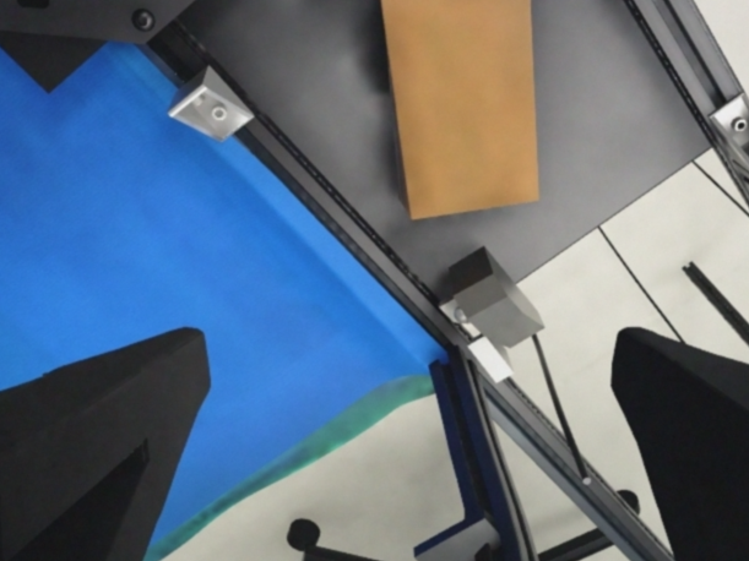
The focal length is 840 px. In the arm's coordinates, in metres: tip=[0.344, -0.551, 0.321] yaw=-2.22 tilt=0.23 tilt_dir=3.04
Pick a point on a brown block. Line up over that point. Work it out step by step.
Brown block: pixel (437, 56)
Where the gripper would land: (331, 21)
Gap right in the image: about 0.044 m
Gap up in the image: about -0.010 m
Image right, in the arm's axes = (cos(yaw), sin(yaw)) = (cos(-2.22), sin(-2.22)) = (-0.605, -0.797)
Image up, in the arm's axes = (-sin(yaw), cos(yaw)) = (0.797, -0.605)
Move = gap right * image right + gap up * image up = 0.044 * (-0.605, -0.797) + (-0.010) * (0.797, -0.605) = (-0.035, -0.029) m
New position = tip + move = (0.344, -0.551) + (-0.035, -0.029) = (0.309, -0.580) m
Length of the move = sqrt((-0.035)^2 + (-0.029)^2) = 0.045 m
Lined up before the move (within 0.02 m)? 0.045 >= 0.02, so no
